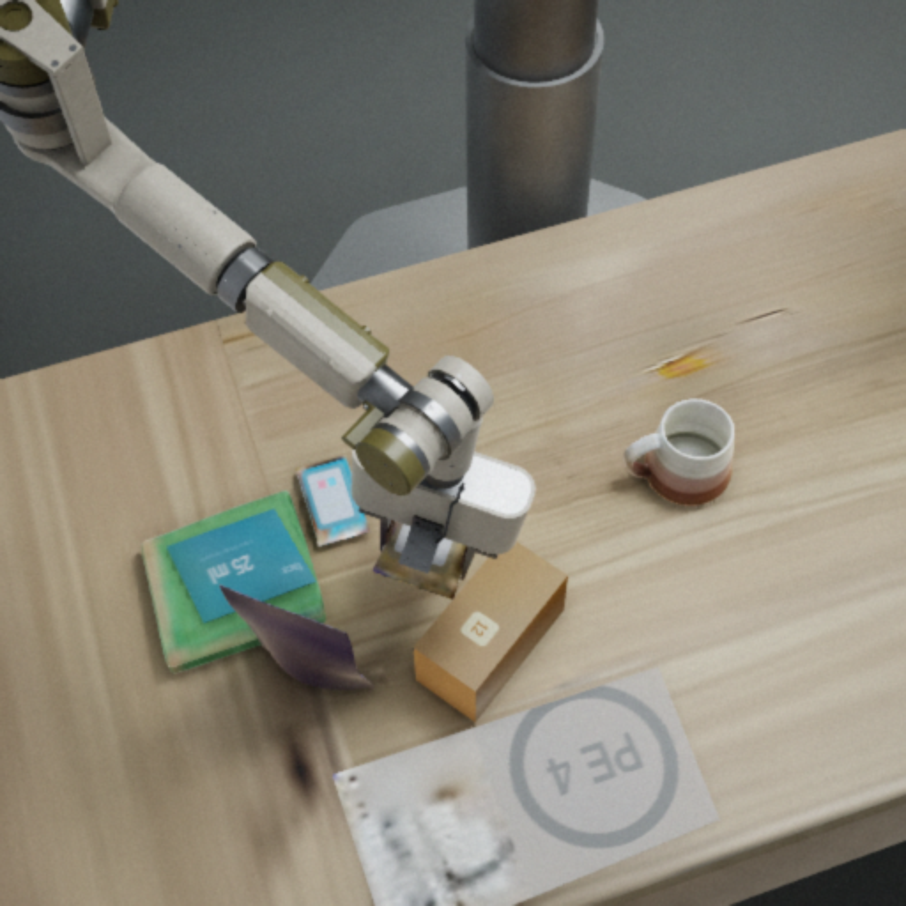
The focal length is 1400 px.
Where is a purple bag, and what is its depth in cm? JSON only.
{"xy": [273, 627], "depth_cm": 127.2}
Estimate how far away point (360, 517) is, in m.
1.451
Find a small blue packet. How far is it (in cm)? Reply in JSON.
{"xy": [330, 505], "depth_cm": 145.9}
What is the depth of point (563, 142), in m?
1.626
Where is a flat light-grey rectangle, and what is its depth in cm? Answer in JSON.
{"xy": [586, 814], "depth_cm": 130.5}
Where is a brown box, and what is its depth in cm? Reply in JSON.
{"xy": [475, 644], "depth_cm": 131.2}
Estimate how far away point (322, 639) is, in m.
1.238
